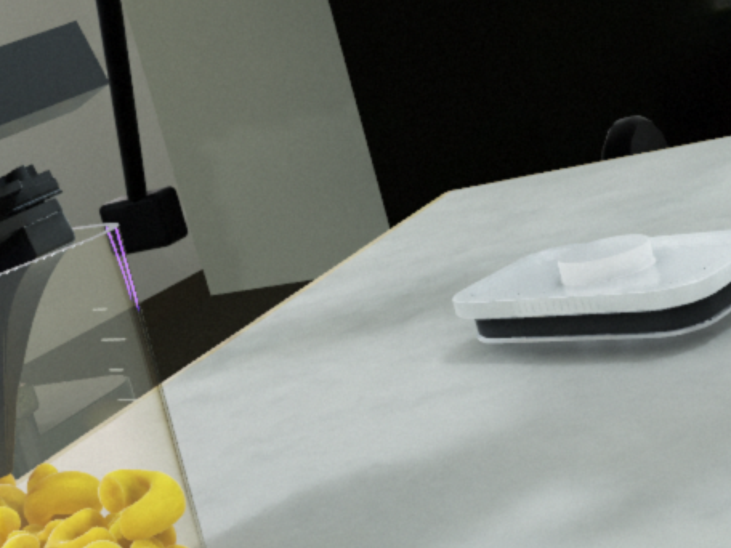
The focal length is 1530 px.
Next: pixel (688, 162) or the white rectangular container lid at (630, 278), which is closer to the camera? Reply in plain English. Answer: The white rectangular container lid at (630, 278) sits closer.
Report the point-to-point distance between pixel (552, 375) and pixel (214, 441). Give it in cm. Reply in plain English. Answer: My estimate is 18.3 centimeters.
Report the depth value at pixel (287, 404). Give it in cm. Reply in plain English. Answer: I'd say 84.5 centimeters.
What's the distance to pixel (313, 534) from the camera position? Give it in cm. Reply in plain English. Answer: Its depth is about 63.6 centimeters.
